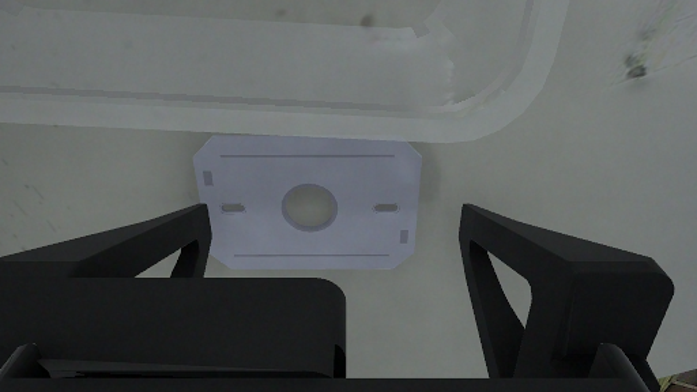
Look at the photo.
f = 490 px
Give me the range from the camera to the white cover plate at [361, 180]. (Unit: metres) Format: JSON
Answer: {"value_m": 0.178}
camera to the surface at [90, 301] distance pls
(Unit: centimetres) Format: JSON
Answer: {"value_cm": 8.7}
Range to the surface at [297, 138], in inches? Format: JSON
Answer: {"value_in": 6.7}
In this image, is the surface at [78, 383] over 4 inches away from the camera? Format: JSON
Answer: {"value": false}
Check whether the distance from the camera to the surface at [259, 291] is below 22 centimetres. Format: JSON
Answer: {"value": true}
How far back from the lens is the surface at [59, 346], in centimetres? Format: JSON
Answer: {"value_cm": 8.1}
